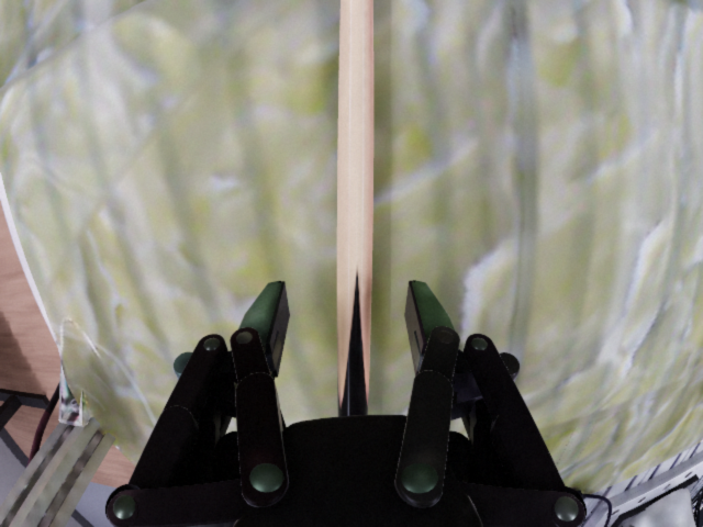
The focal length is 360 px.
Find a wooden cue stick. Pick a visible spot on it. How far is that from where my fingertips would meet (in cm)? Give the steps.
Where the fingertips would meet: pixel (346, 292), depth ≈ 15.7 cm
Wooden cue stick: pixel (358, 111), depth ≈ 12.7 cm
Forward = object depth − fingertip depth = 12.7 − 15.7 = -3.0 cm
Right of the fingertips ≈ 0.5 cm
Down from the fingertips ≈ -6.9 cm
Total distance = √(forward² + right² + down²) = √((-3.0)² + 0.5² + (-6.9)²) = 7.5 cm
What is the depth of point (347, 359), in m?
0.168
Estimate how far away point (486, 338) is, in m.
0.113
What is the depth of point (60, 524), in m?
0.124
